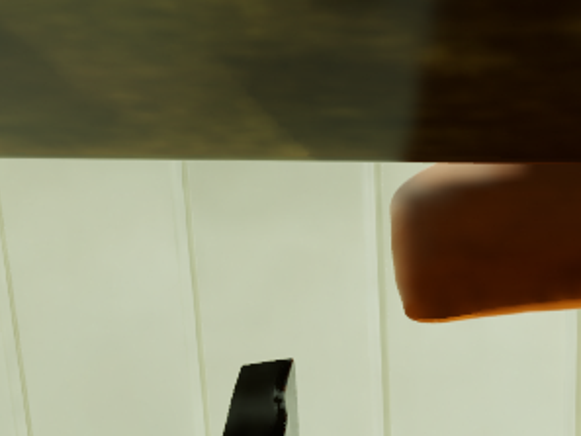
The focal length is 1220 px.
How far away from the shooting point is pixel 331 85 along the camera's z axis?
0.524ft

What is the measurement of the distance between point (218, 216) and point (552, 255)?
1.247 ft

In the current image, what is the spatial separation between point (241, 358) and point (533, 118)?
1.278ft

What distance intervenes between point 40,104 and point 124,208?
0.361 metres

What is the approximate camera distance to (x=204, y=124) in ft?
0.566

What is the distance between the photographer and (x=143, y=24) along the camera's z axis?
155 mm

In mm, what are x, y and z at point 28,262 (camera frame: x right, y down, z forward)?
(-117, 20, 555)

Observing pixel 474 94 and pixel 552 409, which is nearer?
pixel 474 94

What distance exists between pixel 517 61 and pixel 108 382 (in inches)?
17.13

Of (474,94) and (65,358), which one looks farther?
(65,358)

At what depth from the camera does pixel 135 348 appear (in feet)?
1.807

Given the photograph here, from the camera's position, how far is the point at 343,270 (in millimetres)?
513

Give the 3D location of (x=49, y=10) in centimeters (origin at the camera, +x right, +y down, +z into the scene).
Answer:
(-3.0, -2.6, 15.6)

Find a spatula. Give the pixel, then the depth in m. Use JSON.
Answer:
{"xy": [574, 241], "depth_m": 0.152}

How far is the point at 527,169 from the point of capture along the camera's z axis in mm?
191

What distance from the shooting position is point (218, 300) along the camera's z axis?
533 mm

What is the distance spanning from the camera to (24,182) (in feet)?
1.787
